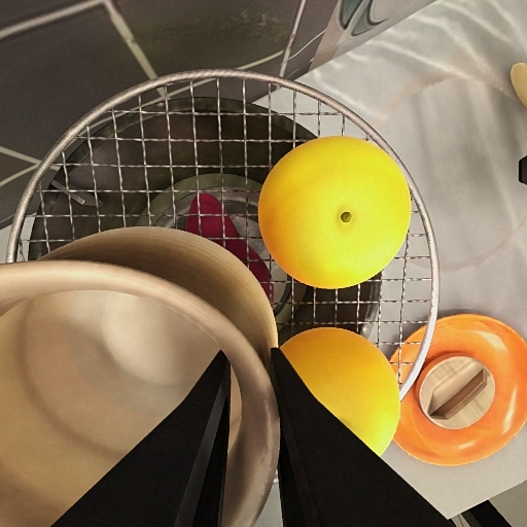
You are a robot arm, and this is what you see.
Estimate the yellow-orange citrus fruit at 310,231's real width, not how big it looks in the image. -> Just about 0.068 m.
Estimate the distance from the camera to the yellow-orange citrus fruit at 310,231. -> 0.130 m from the camera.
